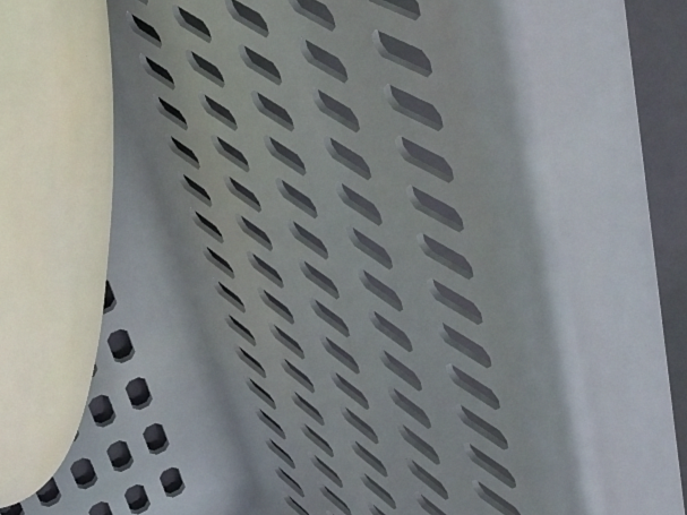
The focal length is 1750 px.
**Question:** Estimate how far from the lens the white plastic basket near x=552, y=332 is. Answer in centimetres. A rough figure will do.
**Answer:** It's 20cm away.

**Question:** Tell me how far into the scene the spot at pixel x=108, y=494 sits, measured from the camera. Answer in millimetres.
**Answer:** The camera is 324mm from the spot at pixel x=108, y=494.

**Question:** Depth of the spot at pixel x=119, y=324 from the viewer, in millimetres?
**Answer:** Close to 304mm.

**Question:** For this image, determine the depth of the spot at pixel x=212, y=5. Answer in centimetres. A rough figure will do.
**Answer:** The spot at pixel x=212, y=5 sits about 23cm away.

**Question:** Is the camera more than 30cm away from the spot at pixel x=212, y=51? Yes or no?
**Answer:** No

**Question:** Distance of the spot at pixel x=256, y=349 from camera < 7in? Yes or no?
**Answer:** No

